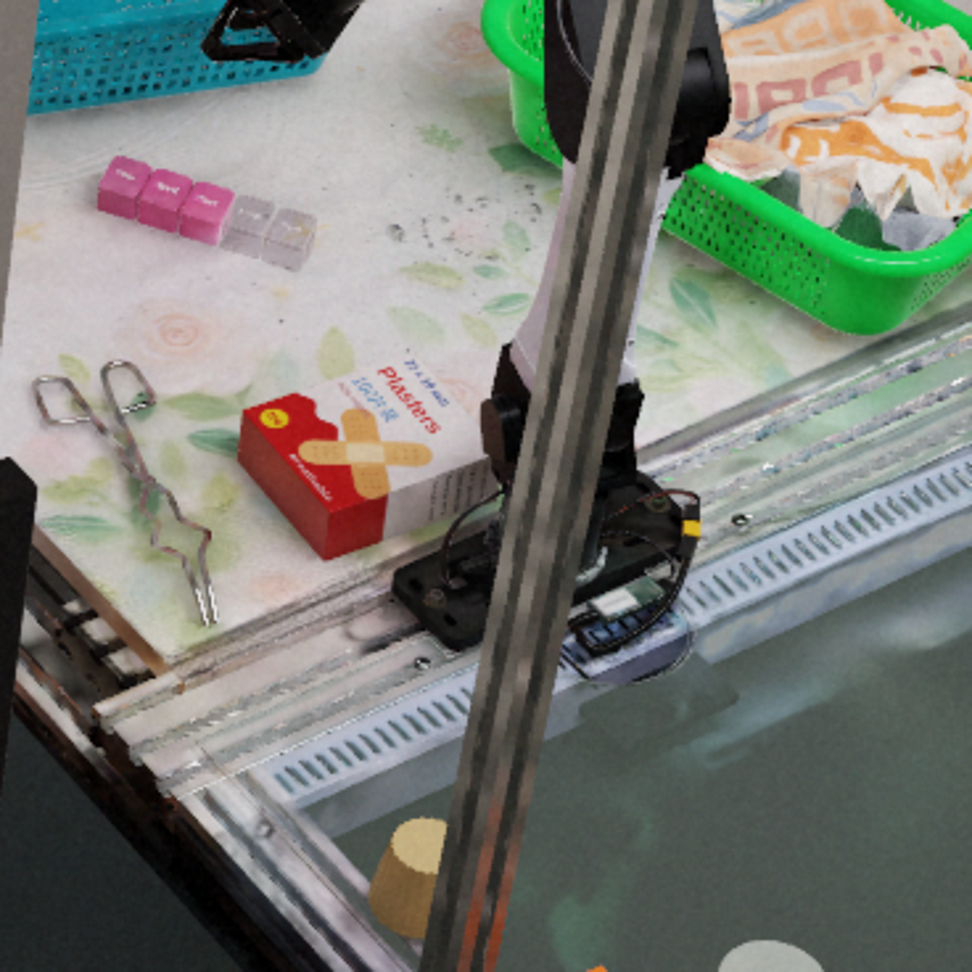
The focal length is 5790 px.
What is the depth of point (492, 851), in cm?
311.1
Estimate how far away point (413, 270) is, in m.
3.80
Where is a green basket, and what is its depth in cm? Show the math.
Location: (843, 302)
Edges: (668, 230), (953, 279)
Span in pixels = √((953 - 668)² + (279 - 230)²) = 289 px
Real span ≈ 19.0 cm
Depth = focal length × real span / span in pixels = 5790 × 19.0 / 289 = 380.7 cm
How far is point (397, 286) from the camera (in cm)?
378.9
